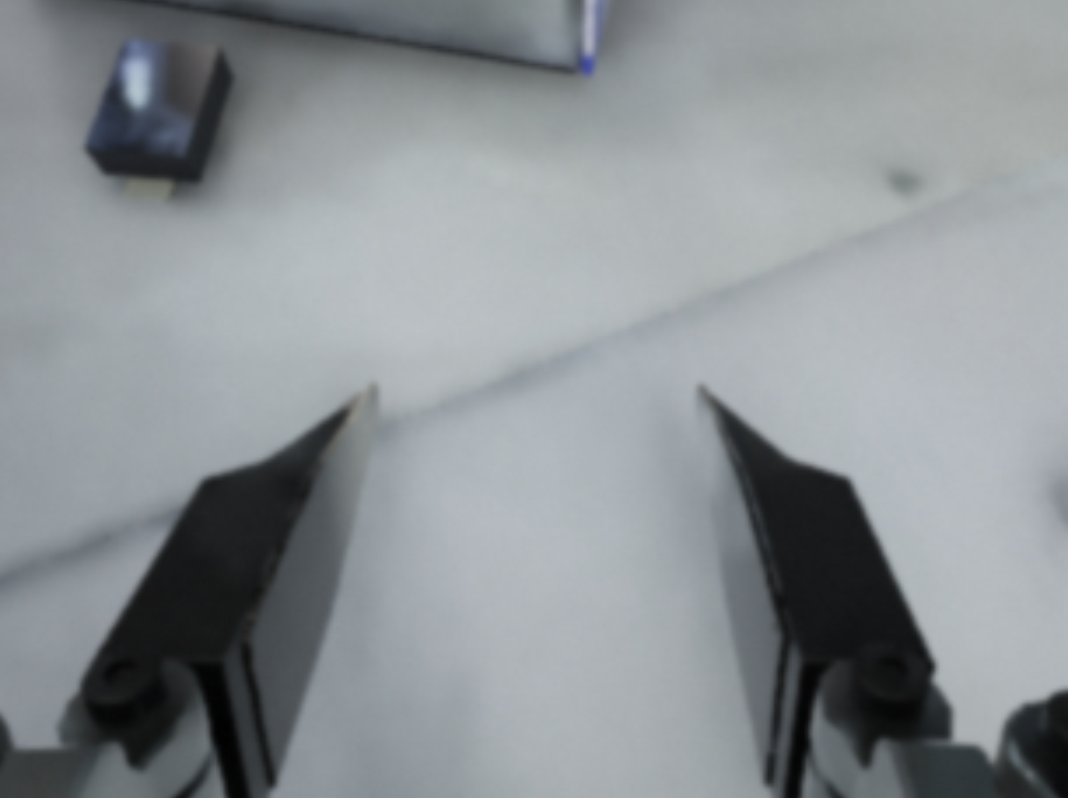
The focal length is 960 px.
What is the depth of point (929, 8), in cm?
21.0
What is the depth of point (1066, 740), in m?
0.07
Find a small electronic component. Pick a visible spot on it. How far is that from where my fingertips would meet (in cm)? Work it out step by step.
Where the fingertips would meet: at (537, 401), depth ≈ 13.6 cm
Small electronic component: at (169, 120), depth ≈ 18.1 cm
Forward = object depth − fingertip depth = 18.1 − 13.6 = 4.5 cm
Right of the fingertips ≈ -7.1 cm
Down from the fingertips ≈ -4.9 cm
Total distance = √(forward² + right² + down²) = √(4.5² + (-7.1)² + (-4.9)²) = 9.7 cm
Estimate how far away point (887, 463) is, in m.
0.17
